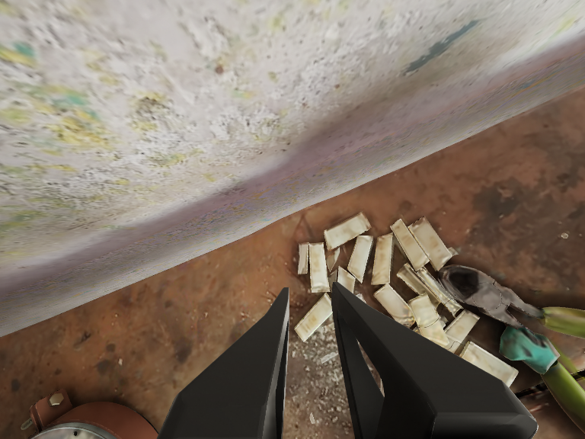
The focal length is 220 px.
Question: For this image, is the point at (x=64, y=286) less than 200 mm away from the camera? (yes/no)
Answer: no

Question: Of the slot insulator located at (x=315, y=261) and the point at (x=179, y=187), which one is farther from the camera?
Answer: the point at (x=179, y=187)

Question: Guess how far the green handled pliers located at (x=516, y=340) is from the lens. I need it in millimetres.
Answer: 151 mm

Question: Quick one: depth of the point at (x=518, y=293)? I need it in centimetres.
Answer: 16.7 cm

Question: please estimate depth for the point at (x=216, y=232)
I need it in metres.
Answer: 0.439 m

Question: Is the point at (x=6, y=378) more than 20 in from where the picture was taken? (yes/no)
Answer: no

